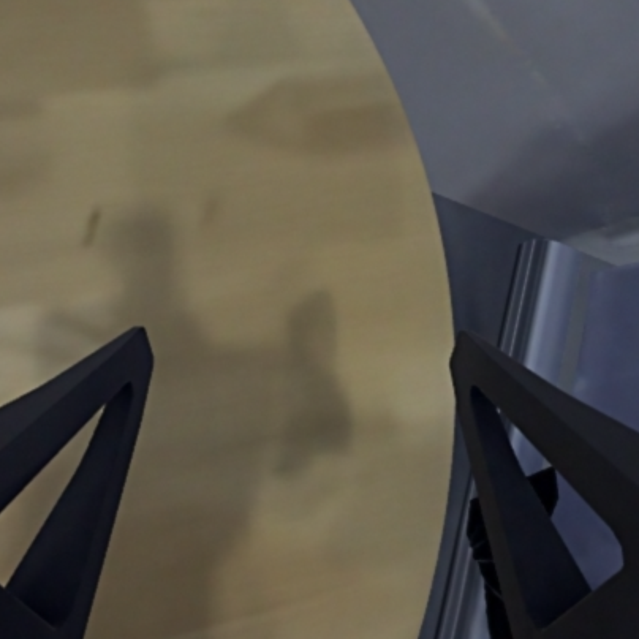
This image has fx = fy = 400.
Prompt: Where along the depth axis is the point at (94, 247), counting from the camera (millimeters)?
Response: 194

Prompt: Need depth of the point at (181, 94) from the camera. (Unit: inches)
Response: 8.0

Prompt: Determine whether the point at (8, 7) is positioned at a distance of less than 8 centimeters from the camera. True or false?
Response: false

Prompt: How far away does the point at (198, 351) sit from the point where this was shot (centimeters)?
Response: 20.0

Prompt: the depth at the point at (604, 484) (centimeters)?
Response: 6.4

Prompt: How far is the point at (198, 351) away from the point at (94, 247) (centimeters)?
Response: 7.3

